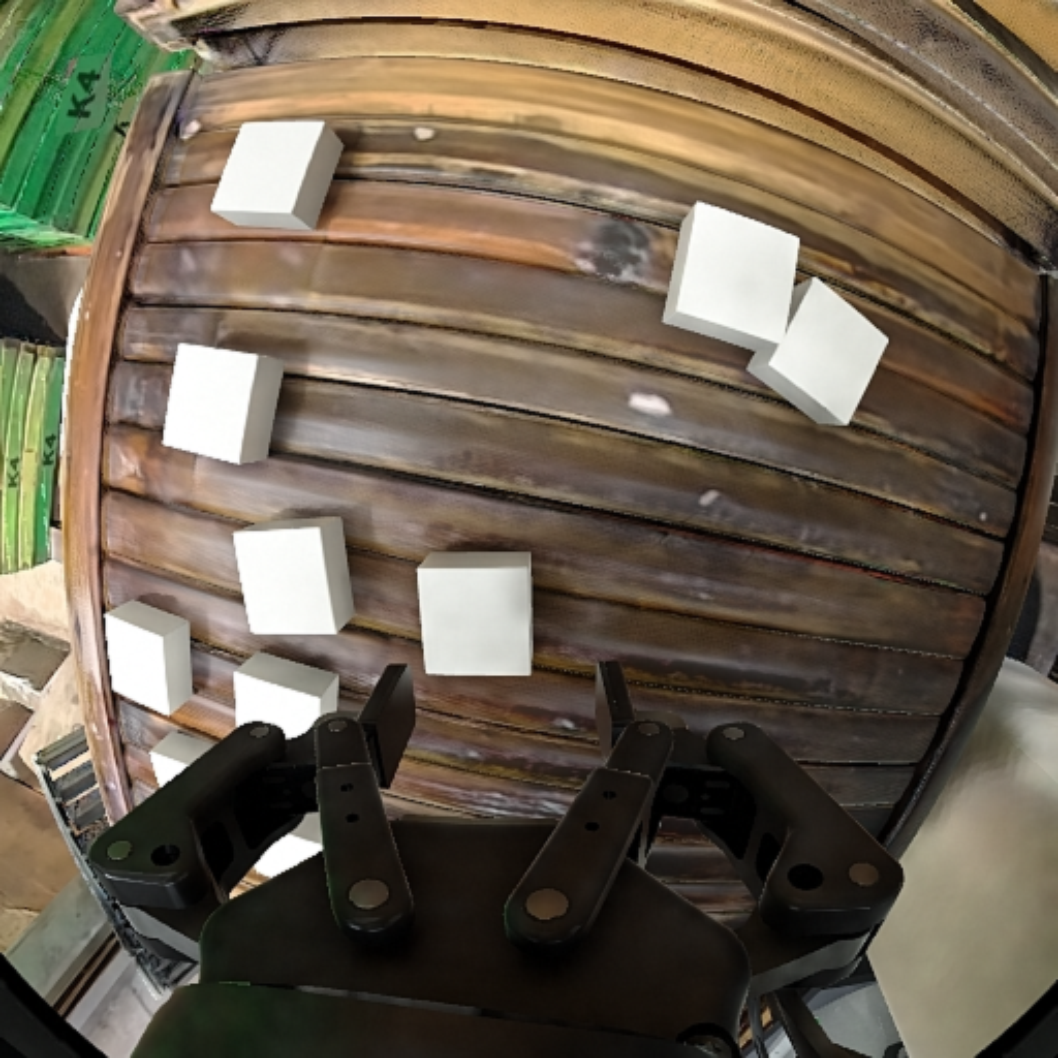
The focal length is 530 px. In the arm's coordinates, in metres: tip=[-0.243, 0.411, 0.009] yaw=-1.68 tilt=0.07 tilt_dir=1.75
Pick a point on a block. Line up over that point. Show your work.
Block: pixel (486, 635)
Going straight down, the gripper lands at: (520, 626)
Error right in the picture ≈ -0.014 m
Error up in the picture ≈ -0.005 m
Picture right, in the arm's axes = (cos(yaw), sin(yaw)) = (cos(-1.68), sin(-1.68)) = (-0.109, -0.994)
Picture up, in the arm's axes = (-sin(yaw), cos(yaw)) = (0.994, -0.109)
Move = error right × picture right + error up × picture up = -0.014 × (-0.109, -0.994) + (-0.005) × (0.994, -0.109) = (-0.003, 0.014) m
Target = tip + move = (-0.243, 0.411) + (-0.003, 0.014) = (-0.246, 0.425) m
Length of the move = √((-0.003)² + 0.014²) = 0.014 m
Already lined up (within 0.02 m)? 0.014 < 0.02, so yes
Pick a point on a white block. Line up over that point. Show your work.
White block: pixel (806, 375)
Going straight down, the gripper lands at: (520, 626)
Error right in the picture ≈ 0.118 m
Error up in the picture ≈ 0.101 m
Picture right, in the arm's axes = (cos(yaw), sin(yaw)) = (cos(-1.68), sin(-1.68)) = (-0.109, -0.994)
Picture up, in the arm's axes = (-sin(yaw), cos(yaw)) = (0.994, -0.109)
Move = error right × picture right + error up × picture up = 0.118 × (-0.109, -0.994) + 0.101 × (0.994, -0.109) = (0.088, -0.128) m
Target = tip + move = (-0.243, 0.411) + (0.088, -0.128) = (-0.155, 0.283) m
Length of the move = √(0.088² + (-0.128)²) = 0.155 m
Already lined up (within 0.02 m)? 0.155 ≥ 0.02, so no
